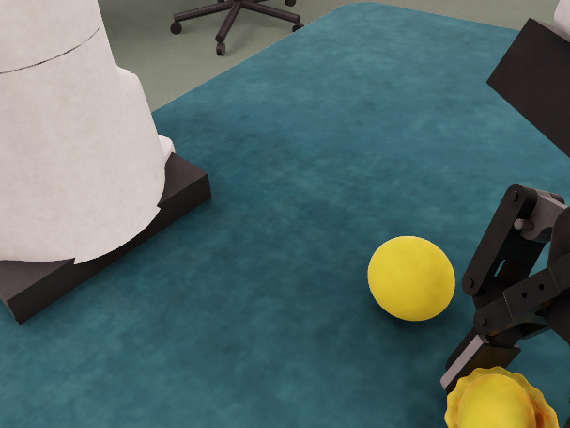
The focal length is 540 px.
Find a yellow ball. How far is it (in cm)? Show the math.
Position in the image: (403, 278)
Edges: (382, 307), (440, 249)
Size in the image = √((440 − 382)² + (307 − 249)²) = 82 px
Actual size ≈ 4.8 cm
Distance from the camera = focal length × actual size / size in the image = 540 × 4.8 / 82 = 31.6 cm
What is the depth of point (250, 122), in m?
0.532
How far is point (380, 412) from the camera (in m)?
0.288
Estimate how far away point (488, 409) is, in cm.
23.4
